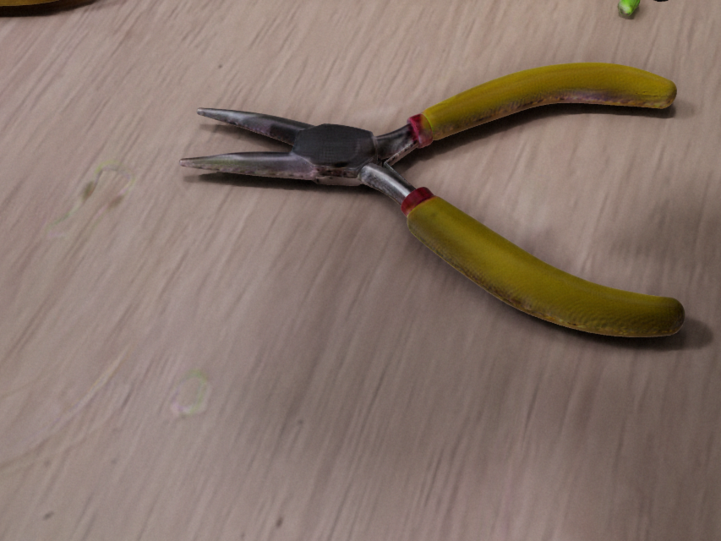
Operator: What distance is the yellow pliers at pixel x=600, y=82 from the camera at, in mm?
Robot: Approx. 226 mm
Operator: The spot at x=629, y=309 is how far from the camera, in mm?
Robot: Approx. 188 mm
Operator: For this image, determine the depth of the spot at x=579, y=269. [mm]
Robot: Approx. 205 mm
Operator: What depth would a depth sensor at the camera report for the spot at x=129, y=126, in mm?
Robot: Approx. 228 mm
Operator: The yellow pliers at pixel x=600, y=82 and the spot at x=506, y=151: distance, in mm?
Robot: Approx. 30 mm
